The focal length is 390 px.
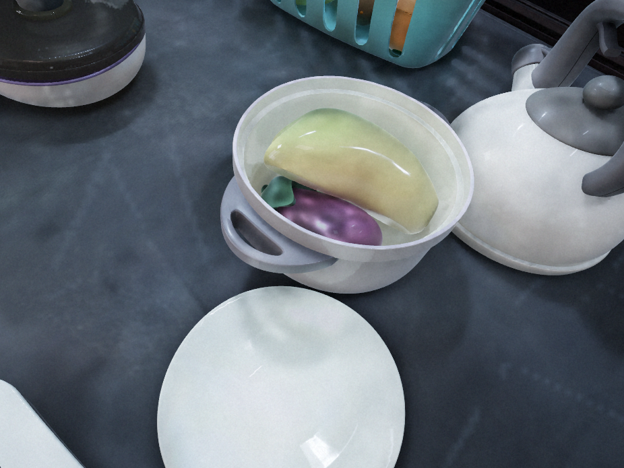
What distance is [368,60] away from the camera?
34.3 cm

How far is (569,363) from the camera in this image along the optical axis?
19.9 cm

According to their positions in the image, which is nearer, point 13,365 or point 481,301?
point 13,365

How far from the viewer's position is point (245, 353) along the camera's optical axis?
0.18 meters

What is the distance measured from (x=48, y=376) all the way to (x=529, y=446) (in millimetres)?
214

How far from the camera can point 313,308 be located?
0.19m

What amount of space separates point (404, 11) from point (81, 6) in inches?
8.99

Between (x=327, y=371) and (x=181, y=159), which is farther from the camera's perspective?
(x=181, y=159)

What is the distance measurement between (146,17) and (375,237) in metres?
0.30

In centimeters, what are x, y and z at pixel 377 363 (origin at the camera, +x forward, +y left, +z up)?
(17.4, -2.9, -5.9)

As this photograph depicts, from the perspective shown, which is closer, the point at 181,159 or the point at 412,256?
the point at 412,256

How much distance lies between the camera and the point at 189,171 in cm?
24.2

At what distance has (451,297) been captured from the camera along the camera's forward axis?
21.3cm

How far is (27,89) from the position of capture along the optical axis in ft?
0.75

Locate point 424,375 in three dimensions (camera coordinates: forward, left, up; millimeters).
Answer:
(186, -55, -68)

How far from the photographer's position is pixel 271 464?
0.15m

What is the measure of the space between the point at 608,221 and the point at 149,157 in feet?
0.86
